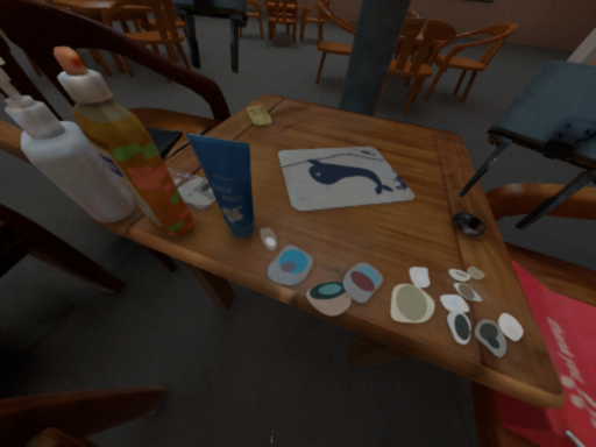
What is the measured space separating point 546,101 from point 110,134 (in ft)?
1.674

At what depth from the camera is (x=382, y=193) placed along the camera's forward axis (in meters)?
0.411

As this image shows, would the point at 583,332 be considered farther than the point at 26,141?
Yes

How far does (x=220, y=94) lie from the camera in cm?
86.4

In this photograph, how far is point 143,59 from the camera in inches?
32.86

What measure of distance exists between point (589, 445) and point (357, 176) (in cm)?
50.4

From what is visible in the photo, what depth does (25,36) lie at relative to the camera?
25.99 inches

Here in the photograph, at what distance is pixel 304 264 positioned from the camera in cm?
29.4

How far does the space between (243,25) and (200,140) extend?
0.433 metres

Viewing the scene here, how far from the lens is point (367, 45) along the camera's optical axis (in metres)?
0.709

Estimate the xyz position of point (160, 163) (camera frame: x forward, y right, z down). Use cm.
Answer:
(23.3, -16.3, -7.1)

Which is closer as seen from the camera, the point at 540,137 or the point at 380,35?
the point at 540,137

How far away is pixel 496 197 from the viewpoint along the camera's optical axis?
20.30 inches

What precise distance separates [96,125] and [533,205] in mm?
836

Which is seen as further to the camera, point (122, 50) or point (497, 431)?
point (122, 50)

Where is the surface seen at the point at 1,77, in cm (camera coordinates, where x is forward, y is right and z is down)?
(19.9, -29.9, -14.8)

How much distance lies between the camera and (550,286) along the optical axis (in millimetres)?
501
